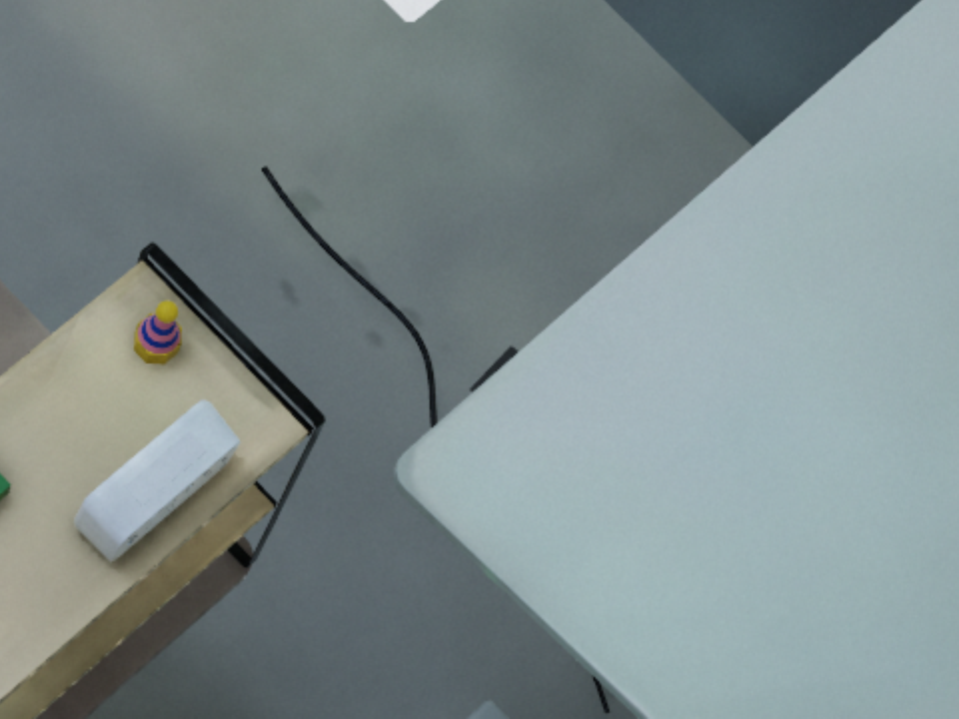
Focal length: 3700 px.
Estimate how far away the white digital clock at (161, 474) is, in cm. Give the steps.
Real span ≈ 14.0 cm
Edge pixels: (88, 538), (225, 421)
Span in pixels = √((225 − 88)² + (538 − 421)²) = 180 px
Distance from the camera = focal length × real span / span in pixels = 3700 × 14.0 / 180 = 287.8 cm
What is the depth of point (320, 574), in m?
4.202
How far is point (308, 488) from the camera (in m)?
4.244
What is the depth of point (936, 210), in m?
3.608
